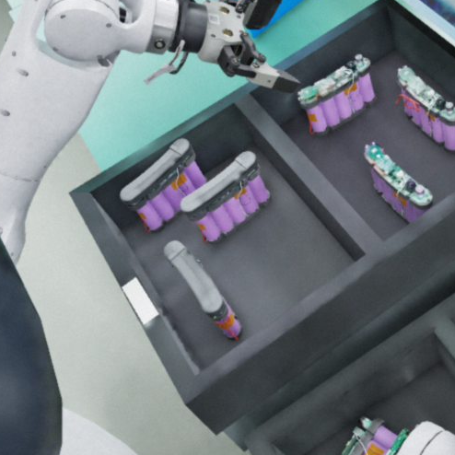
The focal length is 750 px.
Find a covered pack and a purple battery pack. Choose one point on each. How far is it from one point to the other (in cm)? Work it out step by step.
Covered pack: pixel (183, 183), depth ≈ 107.9 cm
Purple battery pack: pixel (232, 332), depth ≈ 95.3 cm
Difference across the image ≈ 19.9 cm
Depth difference = 107.9 − 95.3 = 12.6 cm
Distance = √(difference across the image² + depth difference²) = √(19.9² + 12.6²) = 23.6 cm
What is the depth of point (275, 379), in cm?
91.0
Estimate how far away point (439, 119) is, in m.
1.01
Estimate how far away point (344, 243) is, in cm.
98.1
